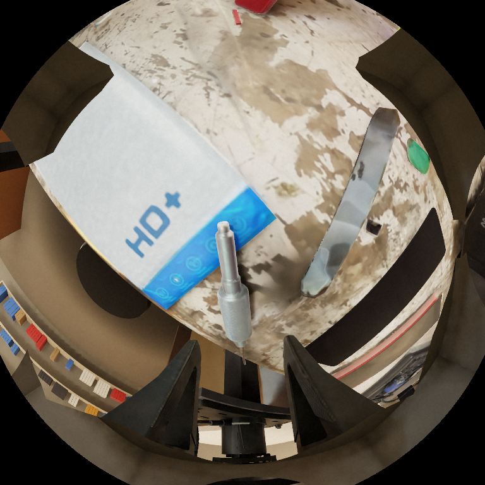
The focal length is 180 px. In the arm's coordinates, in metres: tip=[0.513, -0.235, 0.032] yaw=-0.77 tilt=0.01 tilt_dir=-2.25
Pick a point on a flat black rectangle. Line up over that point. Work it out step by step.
Flat black rectangle: pixel (368, 314)
Where the gripper would land: (241, 335)
Offset right in the image ≈ 0.105 m
Offset up in the image ≈ -0.016 m (measured parallel to the ground, though from here the point appears above the landing spot)
Image right, in the arm's axes = (cos(yaw), sin(yaw)) = (cos(-0.77), sin(-0.77)) = (0.718, -0.696)
Image up, in the arm's axes = (-sin(yaw), cos(yaw)) = (0.696, 0.718)
Move = offset right × image right + offset up × image up = 0.105 × (0.718, -0.696) + (-0.016) × (0.696, 0.718) = (0.064, -0.085) m
Goal = tip + move = (0.513, -0.235) + (0.064, -0.085) = (0.577, -0.320) m
Distance to move = √(0.064² + (-0.085)²) = 0.106 m
Already lined up (within 0.02 m)? 0.106 ≥ 0.02, so no
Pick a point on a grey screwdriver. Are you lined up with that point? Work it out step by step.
Grey screwdriver: pixel (236, 318)
Where the gripper would land: (241, 335)
Offset right in the image ≈ -0.002 m
Offset up in the image ≈ 0.015 m
Image right, in the arm's axes = (cos(yaw), sin(yaw)) = (cos(-0.77), sin(-0.77)) = (0.718, -0.696)
Image up, in the arm's axes = (-sin(yaw), cos(yaw)) = (0.696, 0.718)
Move = offset right × image right + offset up × image up = -0.002 × (0.718, -0.696) + 0.015 × (0.696, 0.718) = (0.009, 0.012) m
Goal = tip + move = (0.513, -0.235) + (0.009, 0.012) = (0.522, -0.223) m
Distance to move = √(0.009² + 0.012²) = 0.015 m
Lined up (within 0.02 m)? 0.015 < 0.02, so yes
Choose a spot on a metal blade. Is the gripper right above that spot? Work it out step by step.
Metal blade: pixel (388, 125)
Where the gripper would land: (241, 335)
Offset right in the image ≈ 0.087 m
Offset up in the image ≈ 0.120 m
Image right, in the arm's axes = (cos(yaw), sin(yaw)) = (cos(-0.77), sin(-0.77)) = (0.718, -0.696)
Image up, in the arm's axes = (-sin(yaw), cos(yaw)) = (0.696, 0.718)
Move = offset right × image right + offset up × image up = 0.087 × (0.718, -0.696) + 0.120 × (0.696, 0.718) = (0.146, 0.026) m
Goal = tip + move = (0.513, -0.235) + (0.146, 0.026) = (0.659, -0.209) m
Distance to move = √(0.146² + 0.026²) = 0.148 m
Lined up (within 0.02 m)? 0.148 ≥ 0.02, so no
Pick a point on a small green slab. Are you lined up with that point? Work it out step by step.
Small green slab: pixel (415, 155)
Where the gripper would land: (241, 335)
Offset right in the image ≈ 0.116 m
Offset up in the image ≈ 0.109 m
Image right, in the arm's axes = (cos(yaw), sin(yaw)) = (cos(-0.77), sin(-0.77)) = (0.718, -0.696)
Image up, in the arm's axes = (-sin(yaw), cos(yaw)) = (0.696, 0.718)
Move = offset right × image right + offset up × image up = 0.116 × (0.718, -0.696) + 0.109 × (0.696, 0.718) = (0.159, -0.002) m
Goal = tip + move = (0.513, -0.235) + (0.159, -0.002) = (0.672, -0.237) m
Distance to move = √(0.159² + (-0.002)²) = 0.159 m
Lined up (within 0.02 m)? 0.159 ≥ 0.02, so no
